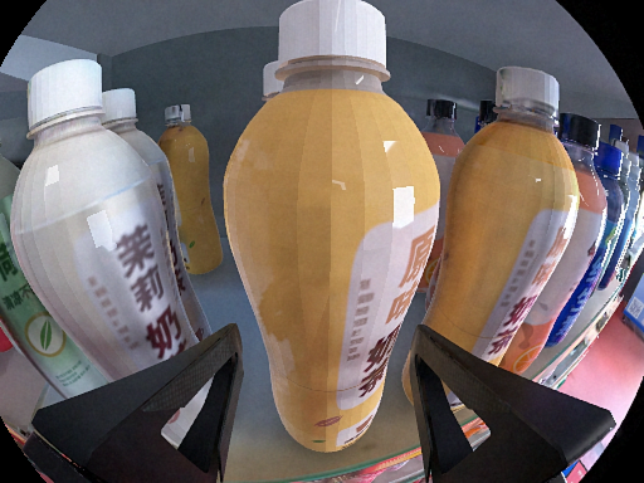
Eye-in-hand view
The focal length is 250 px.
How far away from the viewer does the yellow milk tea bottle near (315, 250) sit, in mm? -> 50 mm
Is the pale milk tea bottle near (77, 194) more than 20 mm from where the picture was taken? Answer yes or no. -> yes
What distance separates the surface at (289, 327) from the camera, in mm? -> 66 mm
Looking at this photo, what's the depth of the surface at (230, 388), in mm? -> 78 mm
